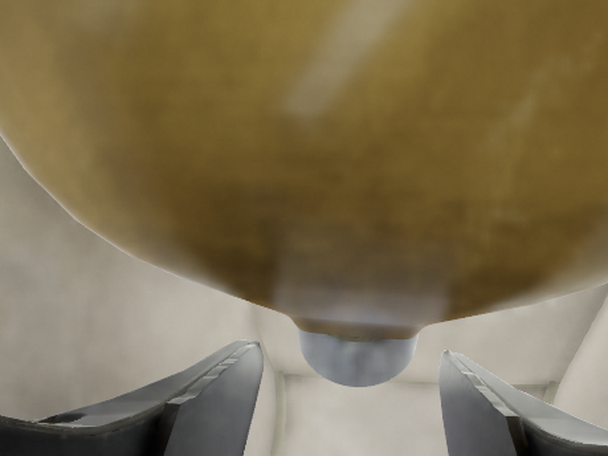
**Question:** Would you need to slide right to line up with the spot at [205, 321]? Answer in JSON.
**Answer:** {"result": false}

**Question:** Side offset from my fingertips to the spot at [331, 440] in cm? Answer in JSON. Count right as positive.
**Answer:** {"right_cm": -1.0}

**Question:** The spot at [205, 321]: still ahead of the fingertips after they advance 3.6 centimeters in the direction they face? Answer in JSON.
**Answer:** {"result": false}

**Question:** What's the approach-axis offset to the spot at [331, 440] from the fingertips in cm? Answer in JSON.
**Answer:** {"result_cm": 1.4}

